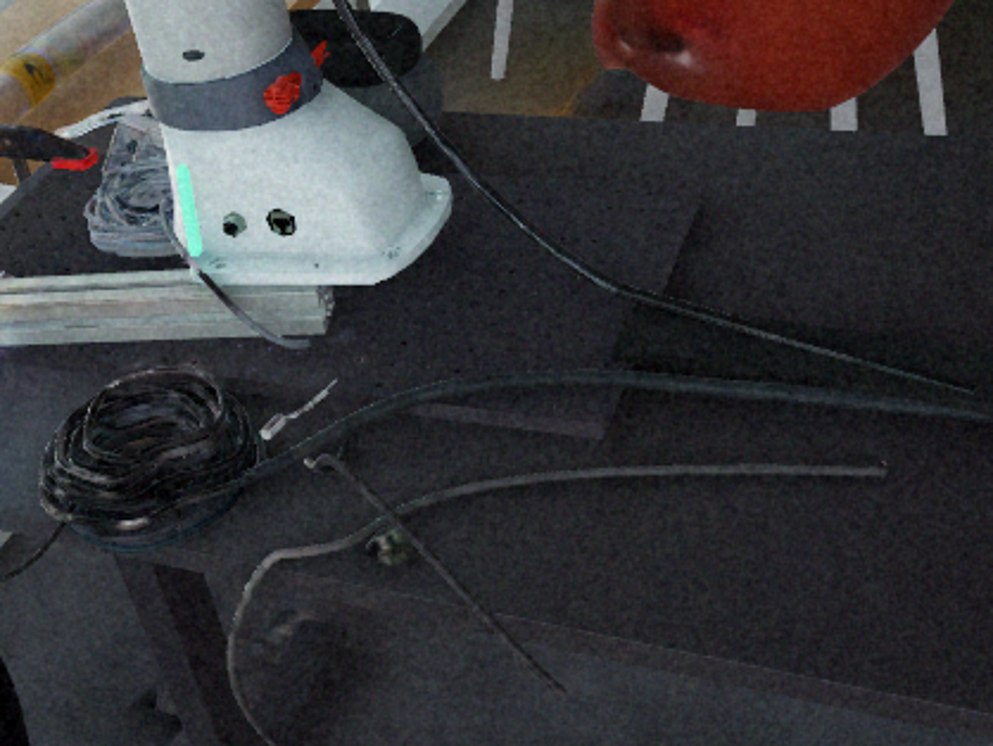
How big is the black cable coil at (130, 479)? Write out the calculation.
Physical size: about 14.8 cm
Edge pixels: (77, 534), (222, 388)
Size in pixels = sqrt((222 - 77)^2 + (534 - 388)^2) = 206 px
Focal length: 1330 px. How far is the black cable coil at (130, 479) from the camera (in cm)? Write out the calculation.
Distance from the camera = focal length * physical size / size in pixels = 1330 * 14.8 / 206 = 95.6 cm
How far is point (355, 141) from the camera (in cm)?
95.7
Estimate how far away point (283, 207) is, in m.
0.962
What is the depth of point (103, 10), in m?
1.697
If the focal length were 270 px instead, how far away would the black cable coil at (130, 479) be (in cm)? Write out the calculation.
Distance from the camera = focal length * physical size / size in pixels = 270 * 14.8 / 206 = 19.4 cm
